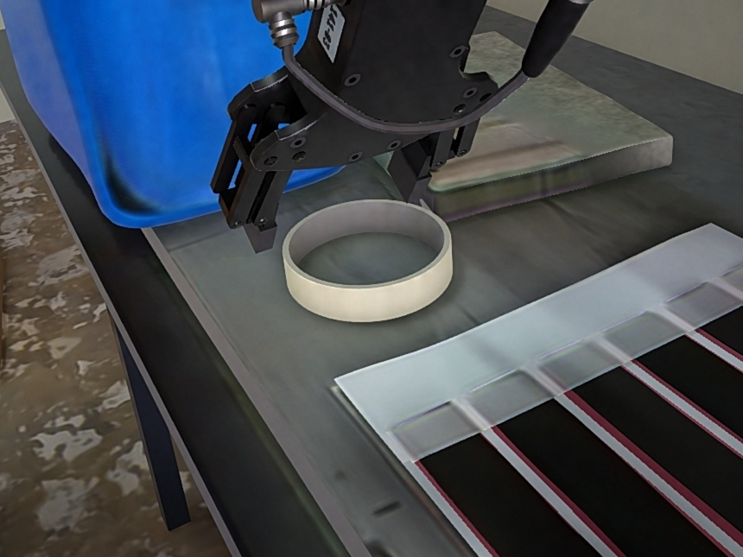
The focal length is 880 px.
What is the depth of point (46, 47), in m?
0.493
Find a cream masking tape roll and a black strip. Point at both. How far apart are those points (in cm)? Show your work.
Cream masking tape roll: at (357, 306), depth ~ 40.6 cm
Black strip: at (681, 458), depth ~ 30.9 cm
Gap in the image plane ~ 11.5 cm
Depth gap = 40.6 - 30.9 = 9.7 cm
Total distance = sqrt(gap in the image plane**2 + depth gap**2) = sqrt(11.5**2 + 9.7**2) = 15.0 cm
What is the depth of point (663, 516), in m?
0.288
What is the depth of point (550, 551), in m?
0.282
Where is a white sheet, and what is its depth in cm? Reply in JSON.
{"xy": [592, 344], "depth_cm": 36.7}
